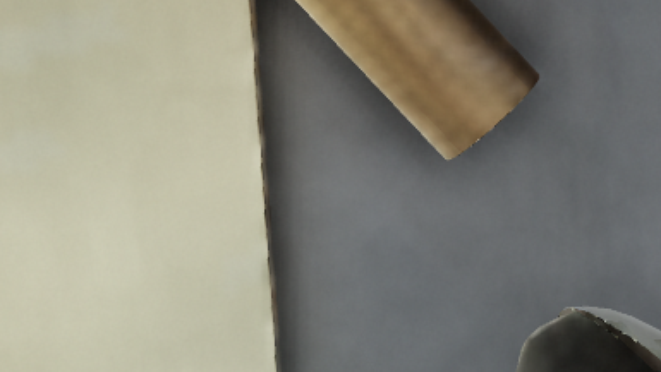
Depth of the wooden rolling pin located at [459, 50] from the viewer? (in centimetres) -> 20.4
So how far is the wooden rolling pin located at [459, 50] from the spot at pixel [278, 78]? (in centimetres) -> 5.4
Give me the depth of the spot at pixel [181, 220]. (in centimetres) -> 24.1
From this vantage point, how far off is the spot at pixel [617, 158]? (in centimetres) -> 23.8
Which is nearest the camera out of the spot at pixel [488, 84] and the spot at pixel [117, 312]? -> spot at pixel [488, 84]
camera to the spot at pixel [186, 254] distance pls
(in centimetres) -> 24.2
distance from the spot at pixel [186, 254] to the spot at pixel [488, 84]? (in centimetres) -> 8.5
